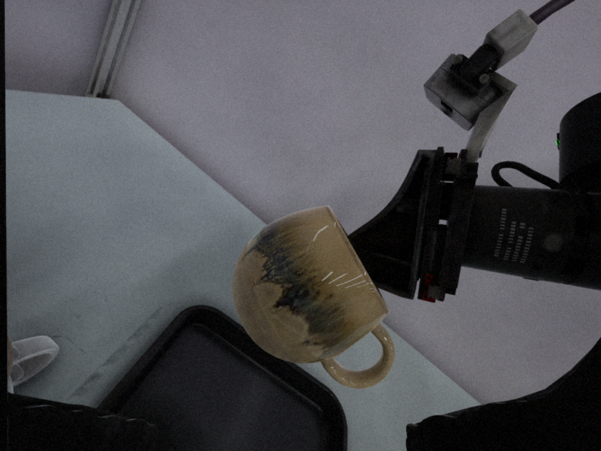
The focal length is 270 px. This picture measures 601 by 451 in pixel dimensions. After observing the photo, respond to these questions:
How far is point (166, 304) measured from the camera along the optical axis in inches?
12.67

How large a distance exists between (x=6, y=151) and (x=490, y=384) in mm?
949

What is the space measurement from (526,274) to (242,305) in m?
0.173

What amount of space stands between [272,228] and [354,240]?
0.249 feet

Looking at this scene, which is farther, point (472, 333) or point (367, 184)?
point (472, 333)

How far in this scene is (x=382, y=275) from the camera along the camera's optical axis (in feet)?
0.696

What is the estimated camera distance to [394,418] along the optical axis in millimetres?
417

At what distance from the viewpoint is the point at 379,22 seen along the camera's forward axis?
436mm

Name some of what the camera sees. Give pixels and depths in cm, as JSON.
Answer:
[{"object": "tan round mug", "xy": [313, 261], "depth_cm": 15.0}]

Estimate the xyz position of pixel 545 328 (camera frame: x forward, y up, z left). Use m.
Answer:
(0.531, -0.203, -0.482)

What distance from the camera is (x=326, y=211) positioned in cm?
17.5

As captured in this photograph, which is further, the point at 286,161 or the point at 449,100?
the point at 286,161

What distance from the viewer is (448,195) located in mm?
196

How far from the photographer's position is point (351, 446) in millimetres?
339

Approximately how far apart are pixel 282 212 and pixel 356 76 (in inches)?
11.72

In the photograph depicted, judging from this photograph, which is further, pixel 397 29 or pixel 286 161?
pixel 286 161

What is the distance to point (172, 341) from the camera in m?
0.291

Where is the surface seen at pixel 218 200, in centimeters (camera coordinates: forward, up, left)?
(54.7, 5.1, 16.6)
